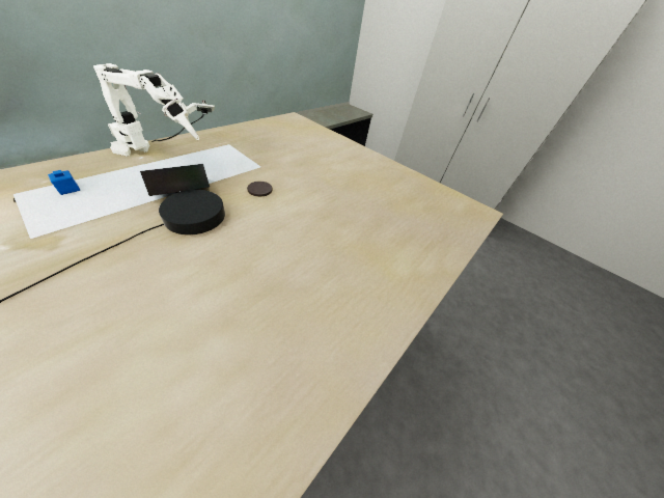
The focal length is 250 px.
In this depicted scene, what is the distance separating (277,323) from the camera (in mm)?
492

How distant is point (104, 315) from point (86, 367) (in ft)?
0.307

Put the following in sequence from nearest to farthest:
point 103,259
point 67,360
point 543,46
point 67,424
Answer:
point 67,424 → point 67,360 → point 103,259 → point 543,46

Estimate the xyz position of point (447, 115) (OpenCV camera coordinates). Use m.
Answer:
(0.824, -0.949, 1.783)

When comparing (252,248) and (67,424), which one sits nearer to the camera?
(67,424)

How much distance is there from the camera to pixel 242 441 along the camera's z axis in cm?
35.9

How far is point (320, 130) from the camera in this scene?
120.9cm

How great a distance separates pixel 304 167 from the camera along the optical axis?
0.936 metres

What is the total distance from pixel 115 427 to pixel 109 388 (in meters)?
0.061

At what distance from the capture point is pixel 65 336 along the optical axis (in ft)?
1.396

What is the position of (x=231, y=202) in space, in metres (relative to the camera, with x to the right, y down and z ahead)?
(-0.294, -0.135, 0.734)

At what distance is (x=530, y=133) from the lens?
152.9cm

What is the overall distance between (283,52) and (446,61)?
118.8cm

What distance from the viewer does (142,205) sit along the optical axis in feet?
2.217

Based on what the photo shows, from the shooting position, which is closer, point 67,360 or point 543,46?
point 67,360

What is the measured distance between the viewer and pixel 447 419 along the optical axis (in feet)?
3.547

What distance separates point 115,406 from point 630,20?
2.215 metres
